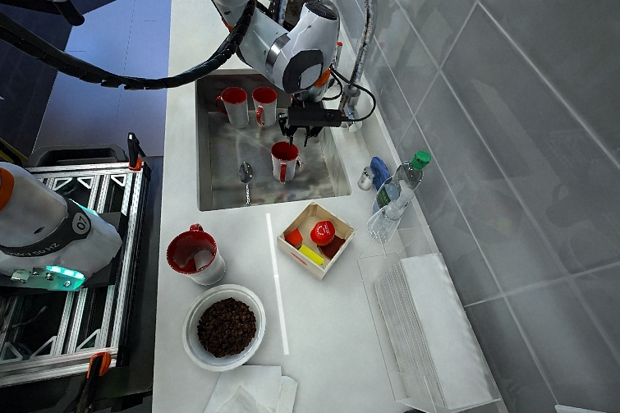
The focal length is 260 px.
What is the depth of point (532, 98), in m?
0.329
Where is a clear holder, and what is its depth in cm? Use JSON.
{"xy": [397, 241], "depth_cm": 56.6}
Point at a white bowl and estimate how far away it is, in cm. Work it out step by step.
Position in the image: (190, 329)
Endpoints: (195, 299), (252, 356)
Span in the image = √((252 - 195)² + (356 - 299)²) = 81 px
Actual span ≈ 15.4 cm
Distance from the camera = focal length × actual span / span in the image = 260 × 15.4 / 81 = 49.4 cm
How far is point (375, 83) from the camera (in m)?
0.716
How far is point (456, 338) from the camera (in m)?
0.413
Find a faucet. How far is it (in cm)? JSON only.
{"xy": [368, 27], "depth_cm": 57.9}
